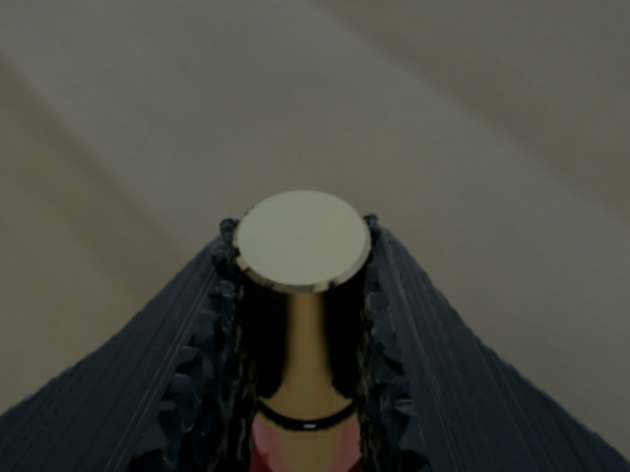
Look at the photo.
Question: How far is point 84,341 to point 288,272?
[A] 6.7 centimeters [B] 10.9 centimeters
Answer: [B] 10.9 centimeters

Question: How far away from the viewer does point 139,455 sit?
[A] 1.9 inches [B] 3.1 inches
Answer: [A] 1.9 inches

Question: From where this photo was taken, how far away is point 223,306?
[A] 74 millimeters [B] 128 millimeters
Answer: [A] 74 millimeters

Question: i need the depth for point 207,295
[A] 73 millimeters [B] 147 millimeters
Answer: [A] 73 millimeters

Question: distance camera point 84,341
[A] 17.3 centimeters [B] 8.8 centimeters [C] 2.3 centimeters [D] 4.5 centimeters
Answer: [A] 17.3 centimeters

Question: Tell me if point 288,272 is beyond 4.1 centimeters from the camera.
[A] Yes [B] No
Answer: [A] Yes

